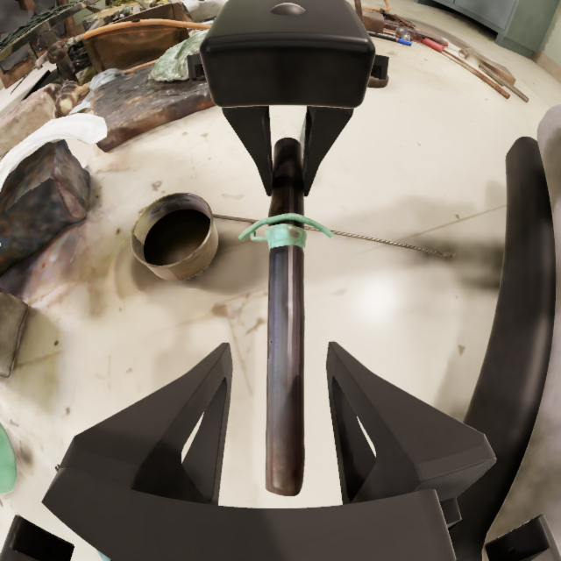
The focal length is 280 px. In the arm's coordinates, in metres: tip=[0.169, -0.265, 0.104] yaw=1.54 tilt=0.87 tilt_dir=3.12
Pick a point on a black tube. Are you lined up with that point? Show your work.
Black tube: at (288, 195)
Going straight down, the gripper lands at: (280, 360)
Error right in the picture ≈ 0.006 m
Error up in the picture ≈ 0.102 m
Picture right, in the arm's axes = (cos(yaw), sin(yaw)) = (cos(1.54), sin(1.54)) = (0.031, 1.000)
Picture up, in the arm's axes = (-sin(yaw), cos(yaw)) = (-1.000, 0.031)
Move = error right × picture right + error up × picture up = 0.006 × (0.031, 1.000) + 0.102 × (-1.000, 0.031) = (-0.102, 0.009) m
New position = tip + move = (0.169, -0.265) + (-0.102, 0.009) = (0.067, -0.256) m
Distance to move = √((-0.102)² + 0.009²) = 0.102 m
Lined up (within 0.02 m)? 0.102 ≥ 0.02, so no
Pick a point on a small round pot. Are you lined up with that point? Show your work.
Small round pot: at (182, 249)
Going straight down, the gripper lands at: (280, 360)
Error right in the picture ≈ -0.097 m
Error up in the picture ≈ 0.115 m
Picture right, in the arm's axes = (cos(yaw), sin(yaw)) = (cos(1.54), sin(1.54)) = (0.031, 1.000)
Picture up, in the arm's axes = (-sin(yaw), cos(yaw)) = (-1.000, 0.031)
Move = error right × picture right + error up × picture up = -0.097 × (0.031, 1.000) + 0.115 × (-1.000, 0.031) = (-0.118, -0.093) m
New position = tip + move = (0.169, -0.265) + (-0.118, -0.093) = (0.051, -0.358) m
Distance to move = √((-0.118)² + (-0.093)²) = 0.150 m
Lined up (within 0.02 m)? 0.150 ≥ 0.02, so no
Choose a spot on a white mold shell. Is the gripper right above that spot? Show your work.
White mold shell: at (89, 131)
Going straight down, the gripper lands at: (280, 360)
Error right in the picture ≈ -0.230 m
Error up in the picture ≈ 0.248 m
Picture right, in the arm's axes = (cos(yaw), sin(yaw)) = (cos(1.54), sin(1.54)) = (0.031, 1.000)
Picture up, in the arm's axes = (-sin(yaw), cos(yaw)) = (-1.000, 0.031)
Move = error right × picture right + error up × picture up = -0.230 × (0.031, 1.000) + 0.248 × (-1.000, 0.031) = (-0.255, -0.222) m
New position = tip + move = (0.169, -0.265) + (-0.255, -0.222) = (-0.086, -0.487) m
Distance to move = √((-0.255)² + (-0.222)²) = 0.338 m
Lined up (within 0.02 m)? 0.338 ≥ 0.02, so no
